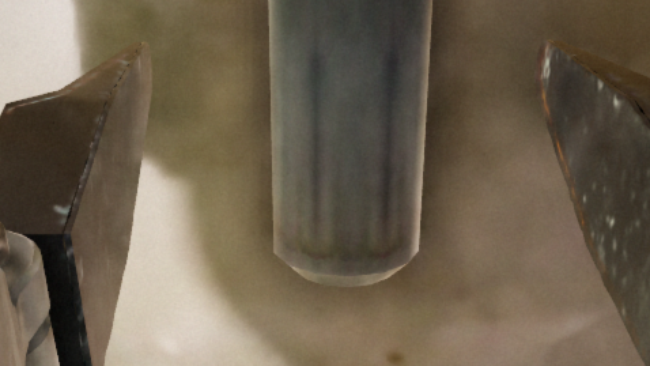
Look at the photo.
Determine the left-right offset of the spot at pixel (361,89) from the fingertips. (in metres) right 0.004 meters
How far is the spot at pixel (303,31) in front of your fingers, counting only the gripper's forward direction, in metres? 0.010 meters
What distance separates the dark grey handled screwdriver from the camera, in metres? 0.137 meters
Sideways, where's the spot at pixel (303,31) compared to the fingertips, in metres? left 0.005 meters
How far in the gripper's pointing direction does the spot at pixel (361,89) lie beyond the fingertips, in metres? 0.005 meters
